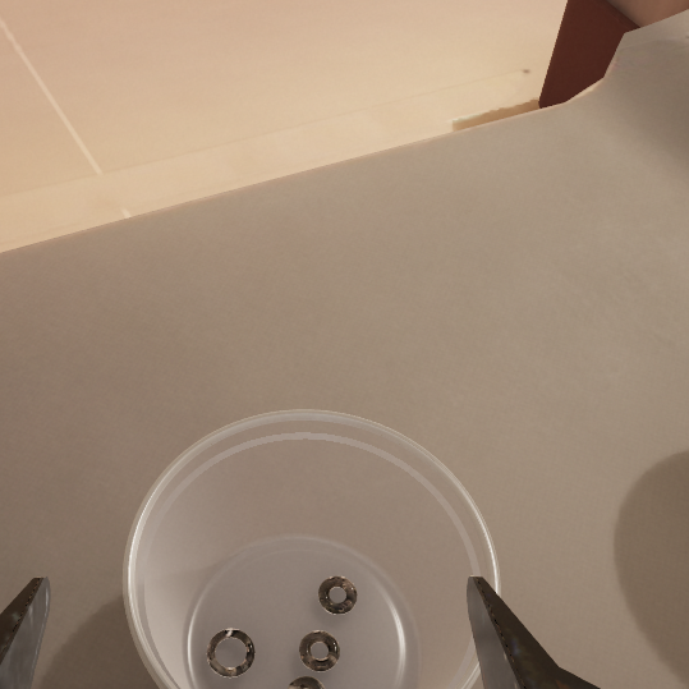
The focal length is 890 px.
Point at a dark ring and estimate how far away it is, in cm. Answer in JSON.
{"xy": [322, 593], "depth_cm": 33.5}
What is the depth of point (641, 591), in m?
0.345
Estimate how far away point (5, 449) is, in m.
0.382
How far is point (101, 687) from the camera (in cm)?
31.6
